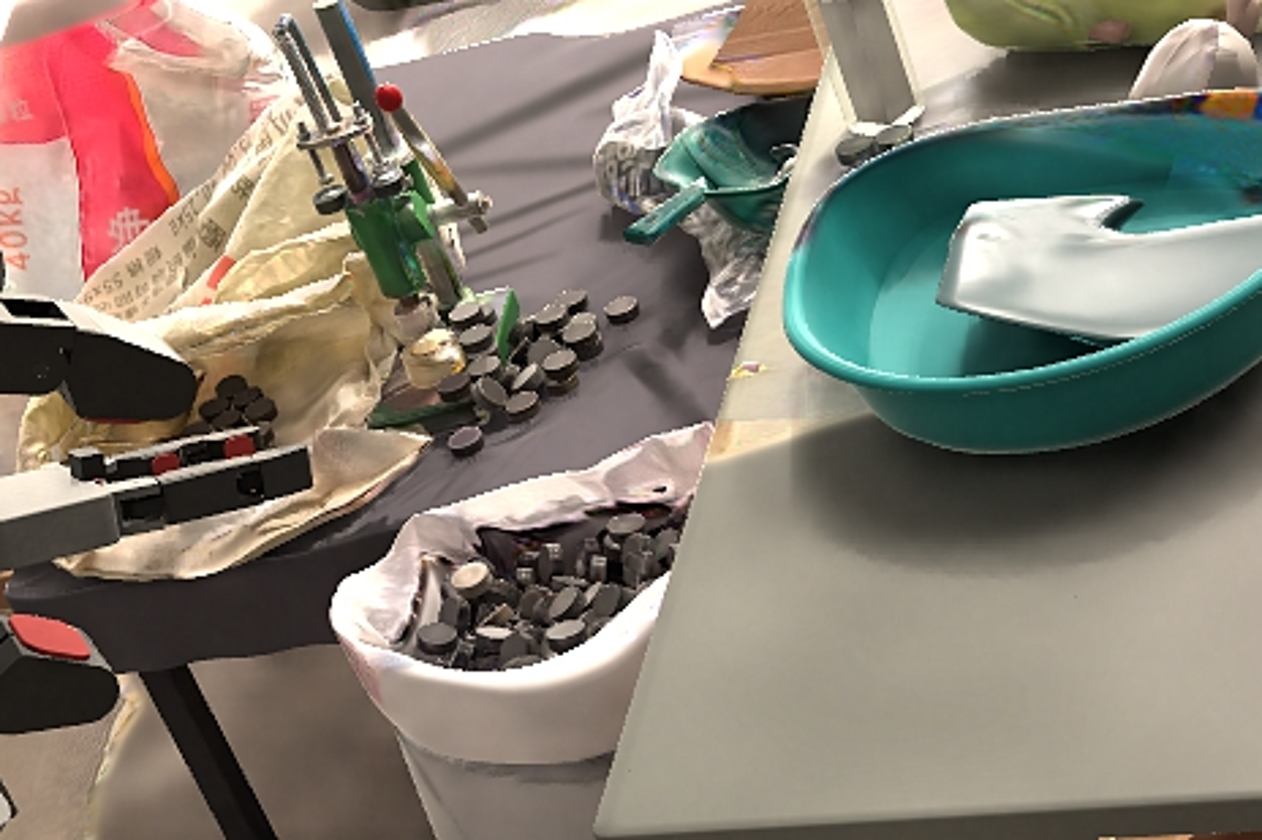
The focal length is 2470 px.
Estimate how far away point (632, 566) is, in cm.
206.9
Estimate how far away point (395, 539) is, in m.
2.192
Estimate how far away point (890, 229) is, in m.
1.882
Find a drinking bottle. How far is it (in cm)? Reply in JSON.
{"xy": [855, 72], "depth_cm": 209.2}
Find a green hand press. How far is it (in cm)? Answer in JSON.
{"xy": [409, 395], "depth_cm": 237.7}
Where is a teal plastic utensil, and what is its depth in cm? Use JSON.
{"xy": [708, 172], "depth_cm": 248.2}
